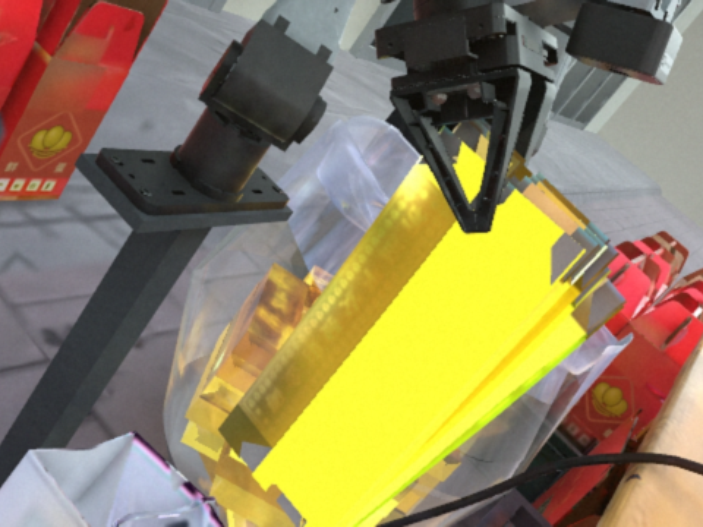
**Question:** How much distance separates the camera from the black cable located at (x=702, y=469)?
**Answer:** 477 millimeters.

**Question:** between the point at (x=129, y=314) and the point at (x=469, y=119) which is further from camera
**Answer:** The point at (x=129, y=314).

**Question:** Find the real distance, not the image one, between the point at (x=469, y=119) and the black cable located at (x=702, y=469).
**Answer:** 278 millimeters.

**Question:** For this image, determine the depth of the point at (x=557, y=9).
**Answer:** 365 millimeters.

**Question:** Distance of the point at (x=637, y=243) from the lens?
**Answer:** 1642 millimeters.

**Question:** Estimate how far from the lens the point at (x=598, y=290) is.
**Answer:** 378 millimeters.

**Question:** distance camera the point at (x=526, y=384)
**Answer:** 404 millimeters.

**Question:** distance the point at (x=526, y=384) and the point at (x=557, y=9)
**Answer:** 191 millimeters.

